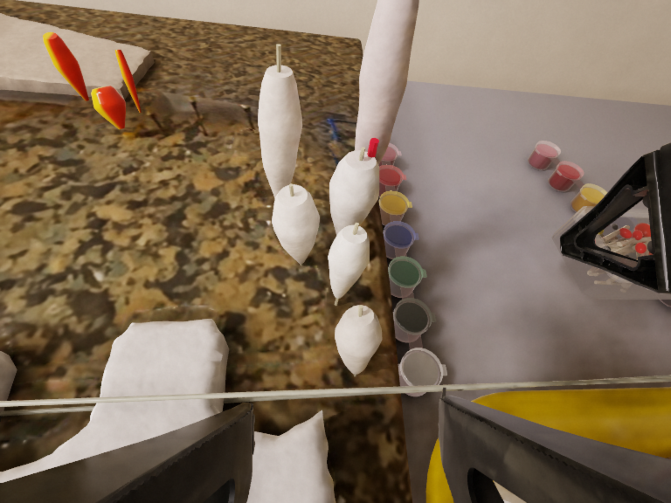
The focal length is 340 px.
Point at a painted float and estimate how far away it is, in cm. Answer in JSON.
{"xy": [70, 67], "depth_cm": 20.5}
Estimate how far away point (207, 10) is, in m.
0.429
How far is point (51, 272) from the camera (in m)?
0.161
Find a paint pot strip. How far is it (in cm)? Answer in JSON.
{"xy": [562, 175], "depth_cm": 30.8}
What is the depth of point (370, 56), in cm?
11.0
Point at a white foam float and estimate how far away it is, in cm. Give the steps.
Position in the image: (355, 327)
Edge pixels: (336, 326), (376, 351)
Apparent size = √((376 − 336)² + (351 − 326)²) = 47 px
Physical size ≈ 1.7 cm
Depth = focal length × physical size / apparent size = 340 × 1.7 / 47 = 12.3 cm
